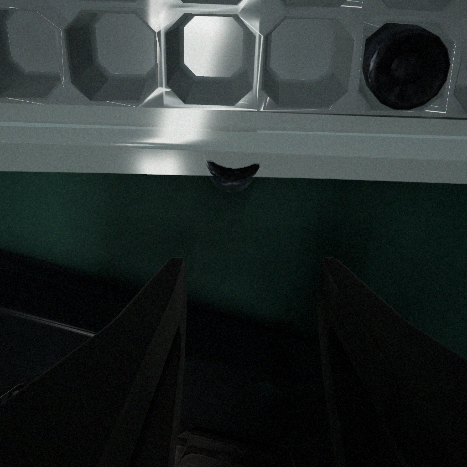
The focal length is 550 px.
In this image, the spot at pixel column 418, row 79 sits on the gripper's right.
For the fingers to line up with the spot at pixel column 256, row 441, the hand should shift 0.4cm right.
The TCP must translate sideways to align with the spot at pixel column 67, row 267, by 5.3cm left.
